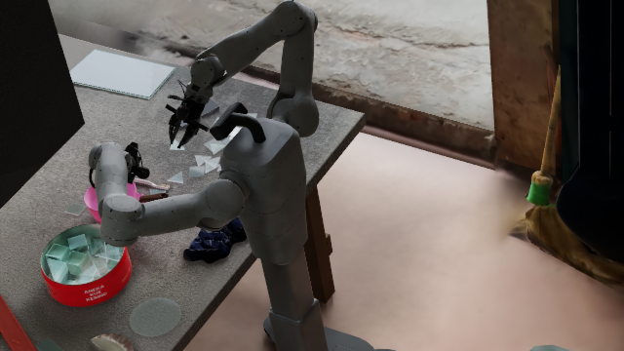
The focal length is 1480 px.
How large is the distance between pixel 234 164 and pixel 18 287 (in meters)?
0.903

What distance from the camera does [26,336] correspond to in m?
4.301

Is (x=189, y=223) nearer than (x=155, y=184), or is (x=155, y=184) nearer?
(x=189, y=223)

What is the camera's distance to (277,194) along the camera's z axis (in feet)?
13.279

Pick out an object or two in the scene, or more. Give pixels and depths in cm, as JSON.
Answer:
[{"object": "straw broom", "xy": [556, 237], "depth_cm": 535.7}, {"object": "flat rectangular panel", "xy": [146, 74], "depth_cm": 517.3}, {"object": "translucent green glass", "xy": [53, 253], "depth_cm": 444.9}, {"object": "round glass disc", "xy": [150, 311], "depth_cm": 432.4}, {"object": "red round tin", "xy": [66, 297], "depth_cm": 436.3}]

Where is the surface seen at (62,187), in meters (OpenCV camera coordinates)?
(-0.806, 0.039, 4.793)

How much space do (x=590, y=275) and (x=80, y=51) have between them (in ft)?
6.547

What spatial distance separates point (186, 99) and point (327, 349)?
91.8 cm

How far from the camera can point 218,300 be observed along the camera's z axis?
14.311 feet

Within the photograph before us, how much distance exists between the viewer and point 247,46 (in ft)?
14.095

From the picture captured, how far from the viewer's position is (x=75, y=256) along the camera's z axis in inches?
175.67

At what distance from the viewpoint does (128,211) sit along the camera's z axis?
3787 millimetres

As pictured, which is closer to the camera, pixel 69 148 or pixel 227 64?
pixel 227 64

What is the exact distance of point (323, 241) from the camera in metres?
5.177

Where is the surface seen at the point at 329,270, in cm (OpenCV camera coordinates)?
(6.1, 33.9, 528.0)

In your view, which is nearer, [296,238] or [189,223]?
[189,223]

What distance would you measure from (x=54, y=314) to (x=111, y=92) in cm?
104.0

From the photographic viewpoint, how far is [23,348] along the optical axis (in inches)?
168.02
